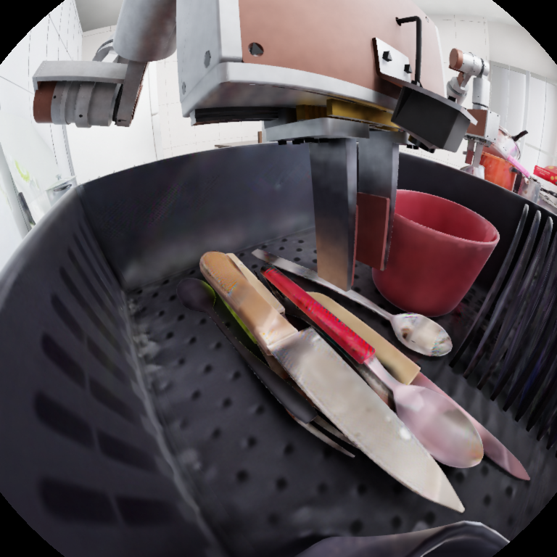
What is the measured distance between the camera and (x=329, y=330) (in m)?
0.135

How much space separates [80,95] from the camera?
15.3 centimetres

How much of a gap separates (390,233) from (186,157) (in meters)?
0.167

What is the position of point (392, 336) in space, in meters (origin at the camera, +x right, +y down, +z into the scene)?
(0.079, 0.040, 0.151)

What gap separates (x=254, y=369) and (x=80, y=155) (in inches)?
72.09

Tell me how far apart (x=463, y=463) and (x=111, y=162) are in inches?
75.45

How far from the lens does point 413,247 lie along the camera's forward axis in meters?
0.134

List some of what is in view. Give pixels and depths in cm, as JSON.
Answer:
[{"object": "black-handled utensil", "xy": [280, 389], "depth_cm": 11.5}, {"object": "steel tablespoon", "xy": [437, 338], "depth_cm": 14.2}, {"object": "kitchen knife", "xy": [318, 357], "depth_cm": 11.9}, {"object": "red handled spoon", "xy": [428, 417], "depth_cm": 9.6}]

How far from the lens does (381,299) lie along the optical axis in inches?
7.21

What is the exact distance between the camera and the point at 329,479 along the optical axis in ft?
0.271

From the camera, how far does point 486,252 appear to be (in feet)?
0.373

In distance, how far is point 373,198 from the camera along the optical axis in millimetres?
119

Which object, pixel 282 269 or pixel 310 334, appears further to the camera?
pixel 282 269

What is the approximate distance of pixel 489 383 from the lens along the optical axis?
0.358 ft

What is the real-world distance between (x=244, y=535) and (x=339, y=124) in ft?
0.541

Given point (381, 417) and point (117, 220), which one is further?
point (117, 220)

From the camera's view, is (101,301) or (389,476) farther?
(101,301)

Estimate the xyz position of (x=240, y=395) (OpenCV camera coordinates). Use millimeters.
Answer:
(-21, 64, 121)
